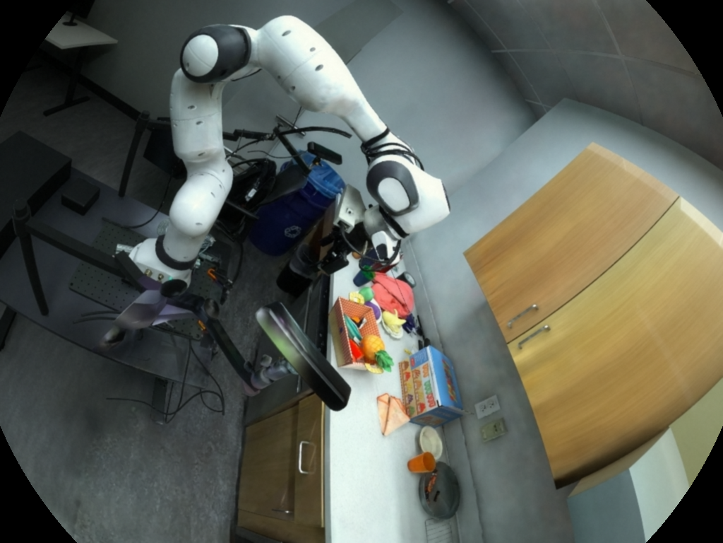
Estimate the camera's range to the spot at pixel (x=200, y=269). Approximately 0.835 metres.
Between the stuffed pineapple located at (x=370, y=349) and the wooden drawer located at (x=306, y=508), which is nearer the lens? The wooden drawer.
Would you say the blue play food box located at (x=428, y=401) or the cabinet door located at (x=534, y=258) is farther from the camera? The blue play food box.
Distance from camera: which is greater, the spot at pixel (x=445, y=249) or the spot at pixel (x=627, y=420)? The spot at pixel (x=445, y=249).
How far does the camera sit from the spot at pixel (x=224, y=445)? Approximately 1.106 metres.
Find out if the spot at pixel (x=291, y=70) is farther than 0.15 metres from the camera
Return a boolean. True
